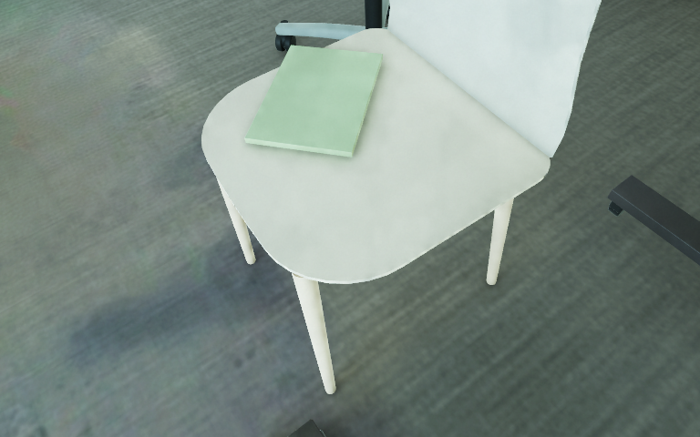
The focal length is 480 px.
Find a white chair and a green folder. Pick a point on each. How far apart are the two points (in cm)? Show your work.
White chair: pixel (481, 110), depth ≈ 76.0 cm
Green folder: pixel (332, 106), depth ≈ 76.6 cm
Offset in the image plane ≈ 23.8 cm
Depth offset = 76.6 - 76.0 = 0.6 cm
Straight-line distance = √(offset in the image plane² + depth offset²) = √(23.8² + 0.6²) = 23.8 cm
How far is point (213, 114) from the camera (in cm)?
79.2
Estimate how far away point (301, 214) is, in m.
0.661
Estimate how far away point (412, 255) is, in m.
0.611
